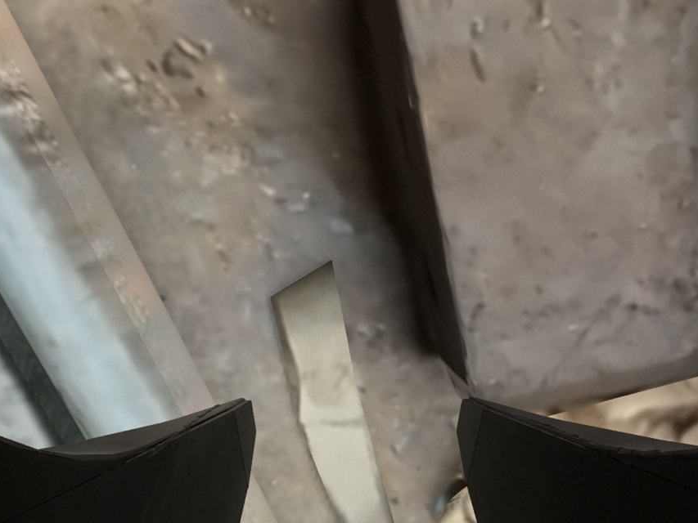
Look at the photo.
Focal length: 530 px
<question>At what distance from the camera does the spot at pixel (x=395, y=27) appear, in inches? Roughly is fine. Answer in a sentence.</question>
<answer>In camera coordinates, the spot at pixel (x=395, y=27) has a depth of 7 in.</answer>
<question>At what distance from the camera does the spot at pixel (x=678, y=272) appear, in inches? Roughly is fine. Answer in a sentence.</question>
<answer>In camera coordinates, the spot at pixel (x=678, y=272) has a depth of 8 in.</answer>
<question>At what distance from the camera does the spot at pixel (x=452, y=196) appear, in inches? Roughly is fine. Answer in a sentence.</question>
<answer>In camera coordinates, the spot at pixel (x=452, y=196) has a depth of 7 in.</answer>
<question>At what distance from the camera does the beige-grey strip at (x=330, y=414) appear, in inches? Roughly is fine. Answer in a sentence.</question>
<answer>In camera coordinates, the beige-grey strip at (x=330, y=414) has a depth of 10 in.</answer>
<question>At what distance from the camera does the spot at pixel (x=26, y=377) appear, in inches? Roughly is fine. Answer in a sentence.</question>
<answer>In camera coordinates, the spot at pixel (x=26, y=377) has a depth of 8 in.</answer>
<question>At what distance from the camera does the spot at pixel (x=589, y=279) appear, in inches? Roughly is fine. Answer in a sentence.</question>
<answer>In camera coordinates, the spot at pixel (x=589, y=279) has a depth of 8 in.</answer>
